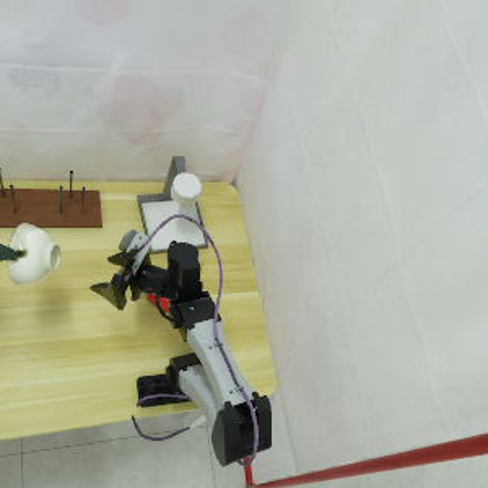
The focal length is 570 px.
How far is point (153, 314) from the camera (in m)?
1.355
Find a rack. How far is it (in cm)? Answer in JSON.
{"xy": [21, 202], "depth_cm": 132.6}
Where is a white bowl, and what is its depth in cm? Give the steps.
Position in the image: (39, 252)
Edges: (33, 226), (33, 284)
Apparent size = 284 − 226 = 58 px
True size ≈ 10.5 cm
Depth = focal length × true size ÷ apparent size = 570 × 10.5 ÷ 58 = 103.2 cm
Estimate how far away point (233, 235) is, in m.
1.512
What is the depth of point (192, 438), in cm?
201.1
